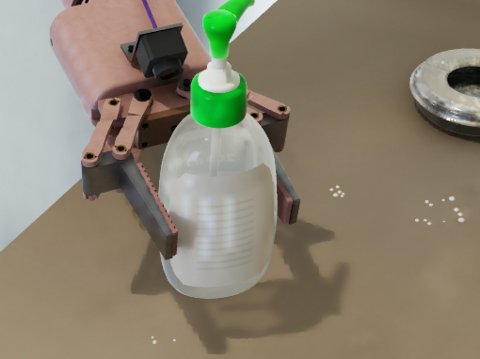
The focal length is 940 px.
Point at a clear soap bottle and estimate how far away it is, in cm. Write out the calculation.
Location: (219, 220)
Endpoints: (163, 206), (276, 205)
Size in pixels = sqrt((276 - 163)^2 + (206 - 205)^2) = 113 px
Actual size ≈ 6.3 cm
Depth = focal length * actual size / size in pixels = 940 * 6.3 / 113 = 52.4 cm
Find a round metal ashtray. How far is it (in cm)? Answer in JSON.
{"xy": [435, 70], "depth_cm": 73.5}
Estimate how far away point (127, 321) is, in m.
0.58
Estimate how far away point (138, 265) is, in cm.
61.9
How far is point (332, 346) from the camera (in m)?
0.56
